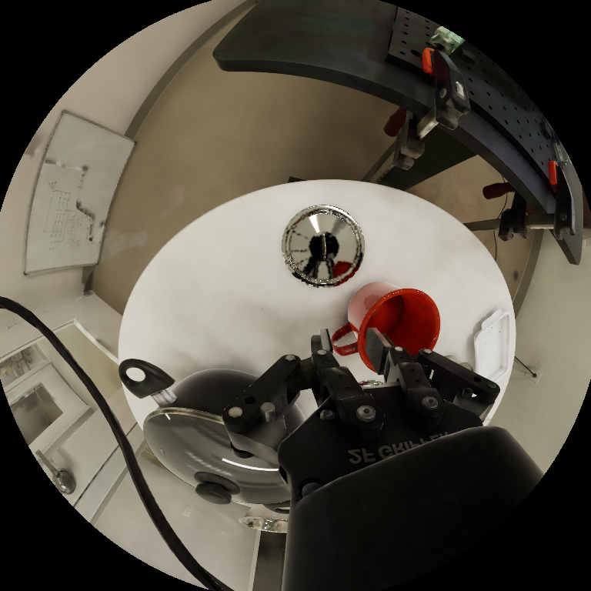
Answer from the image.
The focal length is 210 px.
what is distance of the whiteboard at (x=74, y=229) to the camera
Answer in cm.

69.6

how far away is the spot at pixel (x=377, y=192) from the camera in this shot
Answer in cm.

22.5

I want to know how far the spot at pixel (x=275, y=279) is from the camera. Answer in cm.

25.6

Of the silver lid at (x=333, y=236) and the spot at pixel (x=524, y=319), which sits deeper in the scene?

spot at pixel (x=524, y=319)

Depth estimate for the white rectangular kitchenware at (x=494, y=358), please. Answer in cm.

27.2

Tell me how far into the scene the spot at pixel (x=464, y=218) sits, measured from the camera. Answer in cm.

86.9

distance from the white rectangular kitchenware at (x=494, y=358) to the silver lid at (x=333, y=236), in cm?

39.8

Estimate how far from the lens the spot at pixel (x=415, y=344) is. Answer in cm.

20.8

